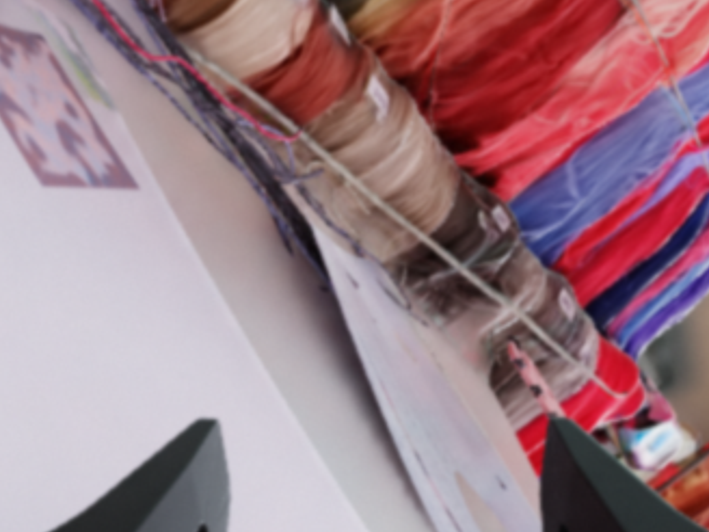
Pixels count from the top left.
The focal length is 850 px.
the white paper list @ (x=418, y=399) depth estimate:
0.466 meters
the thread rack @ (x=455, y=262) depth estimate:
0.612 meters
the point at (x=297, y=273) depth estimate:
0.419 meters
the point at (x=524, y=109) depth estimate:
0.623 meters
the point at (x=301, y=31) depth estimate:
0.504 meters
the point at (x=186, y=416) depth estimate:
0.231 meters
